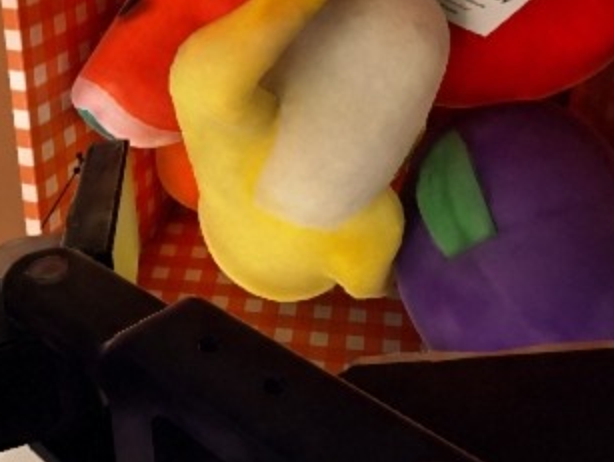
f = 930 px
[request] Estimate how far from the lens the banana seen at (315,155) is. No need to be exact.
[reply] 21 cm
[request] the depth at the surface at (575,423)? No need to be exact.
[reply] 10 cm
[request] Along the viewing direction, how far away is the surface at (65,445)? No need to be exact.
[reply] 12 cm
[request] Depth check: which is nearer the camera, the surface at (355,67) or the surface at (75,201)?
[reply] The surface at (75,201)
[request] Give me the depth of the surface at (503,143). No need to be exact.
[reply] 24 cm
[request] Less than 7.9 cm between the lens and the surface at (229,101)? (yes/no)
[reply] No
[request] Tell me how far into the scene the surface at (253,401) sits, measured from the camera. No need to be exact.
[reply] 9 cm
